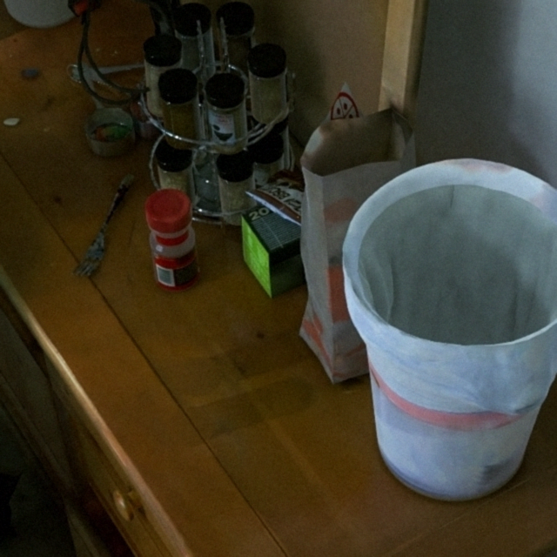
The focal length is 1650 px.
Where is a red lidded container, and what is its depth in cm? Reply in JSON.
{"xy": [179, 265], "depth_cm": 191.6}
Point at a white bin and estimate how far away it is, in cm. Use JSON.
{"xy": [479, 381], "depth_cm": 151.9}
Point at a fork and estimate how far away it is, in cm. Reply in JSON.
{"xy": [91, 258], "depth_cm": 199.1}
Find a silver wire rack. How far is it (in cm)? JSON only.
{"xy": [207, 177], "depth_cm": 205.5}
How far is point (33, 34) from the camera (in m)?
2.241
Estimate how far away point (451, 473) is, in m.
1.714
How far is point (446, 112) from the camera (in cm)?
198.2
